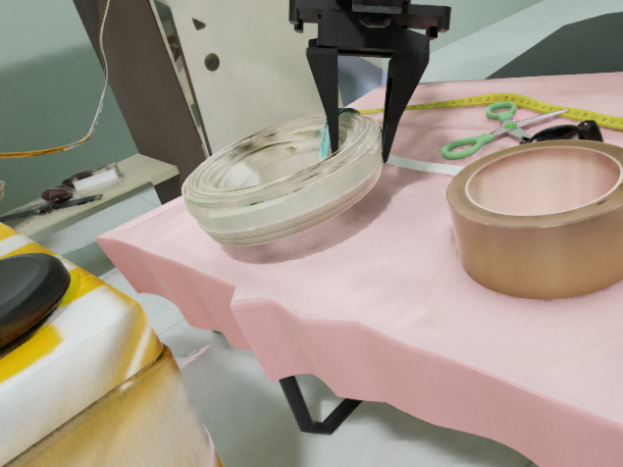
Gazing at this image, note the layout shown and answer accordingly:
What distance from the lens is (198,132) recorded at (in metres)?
0.882

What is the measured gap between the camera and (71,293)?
0.321 m

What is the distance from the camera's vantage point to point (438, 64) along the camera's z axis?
208.3 cm

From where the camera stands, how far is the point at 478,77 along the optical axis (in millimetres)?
1753

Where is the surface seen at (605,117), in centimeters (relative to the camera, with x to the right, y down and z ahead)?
(24.4, -9.6, 41.7)

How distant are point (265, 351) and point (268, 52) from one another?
671 mm

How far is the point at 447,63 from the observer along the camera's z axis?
2.053 metres

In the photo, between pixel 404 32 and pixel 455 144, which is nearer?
pixel 404 32

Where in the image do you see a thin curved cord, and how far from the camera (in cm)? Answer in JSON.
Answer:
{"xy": [17, 155], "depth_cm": 34.2}

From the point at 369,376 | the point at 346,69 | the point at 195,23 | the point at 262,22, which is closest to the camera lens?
the point at 369,376

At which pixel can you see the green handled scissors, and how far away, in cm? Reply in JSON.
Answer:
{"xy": [510, 129], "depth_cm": 45.1}

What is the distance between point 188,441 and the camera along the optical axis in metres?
0.324

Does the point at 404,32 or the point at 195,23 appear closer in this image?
the point at 404,32

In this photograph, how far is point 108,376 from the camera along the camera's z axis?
285 millimetres

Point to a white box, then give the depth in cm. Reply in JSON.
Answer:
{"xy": [104, 180], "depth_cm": 104.0}

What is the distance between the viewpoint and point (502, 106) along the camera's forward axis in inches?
20.17

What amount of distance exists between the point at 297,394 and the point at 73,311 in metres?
0.308

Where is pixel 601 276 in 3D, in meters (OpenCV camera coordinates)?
(0.141, 0.021, 0.245)

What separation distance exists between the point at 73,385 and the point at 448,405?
0.193m

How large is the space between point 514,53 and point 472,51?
0.243m
